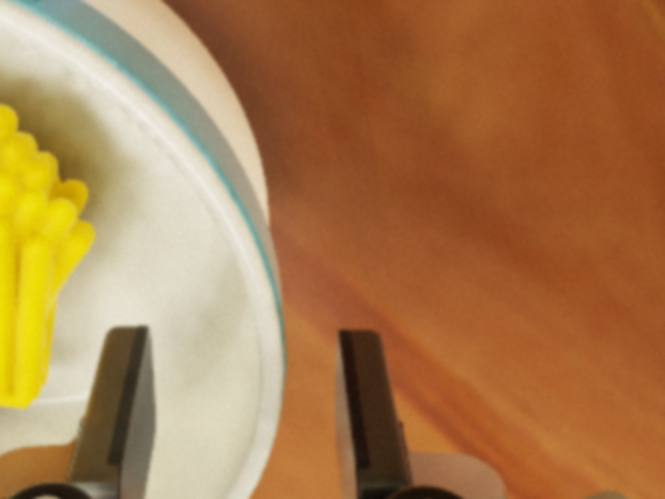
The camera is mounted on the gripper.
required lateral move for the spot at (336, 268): Right.
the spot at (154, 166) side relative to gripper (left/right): Left.
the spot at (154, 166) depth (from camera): 7 inches.
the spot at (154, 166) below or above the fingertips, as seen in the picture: Above.
